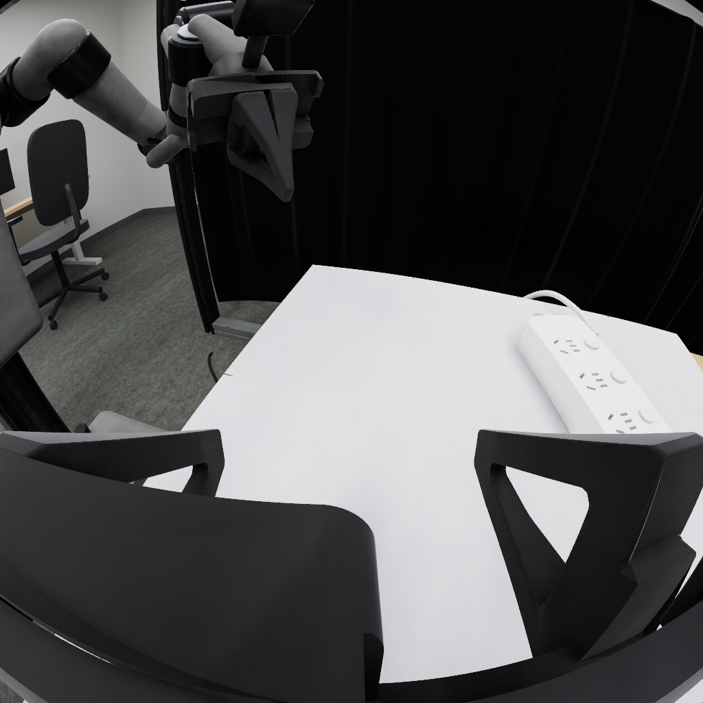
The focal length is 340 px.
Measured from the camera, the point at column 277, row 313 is 33.0 cm away.
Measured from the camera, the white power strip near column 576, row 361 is 22.7 cm away.
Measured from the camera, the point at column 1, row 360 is 29.2 cm away.
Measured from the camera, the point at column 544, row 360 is 24.5 cm away.
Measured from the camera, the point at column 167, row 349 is 132.3 cm away.
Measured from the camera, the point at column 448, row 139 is 85.3 cm away.
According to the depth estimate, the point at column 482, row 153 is 84.8 cm from the camera.
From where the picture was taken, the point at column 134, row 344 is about 135.4 cm away.
